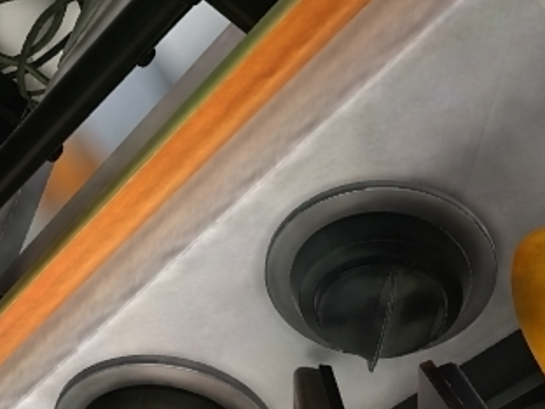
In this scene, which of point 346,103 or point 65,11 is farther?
point 65,11

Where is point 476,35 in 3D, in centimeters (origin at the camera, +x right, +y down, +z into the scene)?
(3.6, -3.0, 16.5)

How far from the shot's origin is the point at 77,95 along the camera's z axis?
0.856 feet

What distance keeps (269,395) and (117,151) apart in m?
0.13

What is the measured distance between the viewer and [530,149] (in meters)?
0.18

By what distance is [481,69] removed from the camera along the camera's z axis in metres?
0.17

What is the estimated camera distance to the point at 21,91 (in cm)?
84.2

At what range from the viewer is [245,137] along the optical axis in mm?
194

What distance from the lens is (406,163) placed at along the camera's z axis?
7.19 inches

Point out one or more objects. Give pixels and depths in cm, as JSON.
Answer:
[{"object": "stove knob", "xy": [388, 313], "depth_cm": 17.9}]

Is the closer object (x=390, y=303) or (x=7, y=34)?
(x=390, y=303)

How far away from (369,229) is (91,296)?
0.08 metres

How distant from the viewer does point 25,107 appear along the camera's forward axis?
2.758 feet

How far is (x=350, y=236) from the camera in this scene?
0.606 ft

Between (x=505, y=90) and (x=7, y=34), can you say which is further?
(x=7, y=34)

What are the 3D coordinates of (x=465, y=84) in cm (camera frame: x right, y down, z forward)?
(3.6, -2.2, 17.1)

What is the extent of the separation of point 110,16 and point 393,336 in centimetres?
39.7

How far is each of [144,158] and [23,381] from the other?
0.08 m
